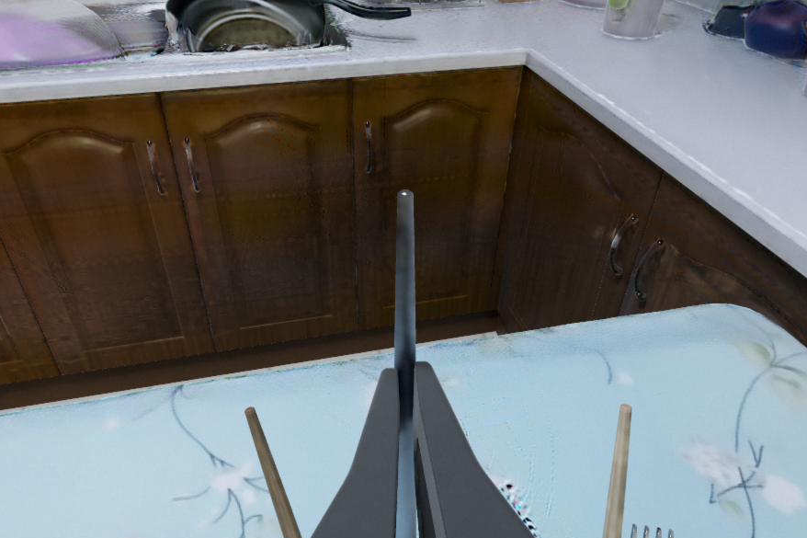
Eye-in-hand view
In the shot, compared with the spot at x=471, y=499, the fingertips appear higher.
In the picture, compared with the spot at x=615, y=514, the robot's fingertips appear higher.
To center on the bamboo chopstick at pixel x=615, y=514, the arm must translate right.
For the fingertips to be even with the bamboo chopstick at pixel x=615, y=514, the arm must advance 0.8 inches.
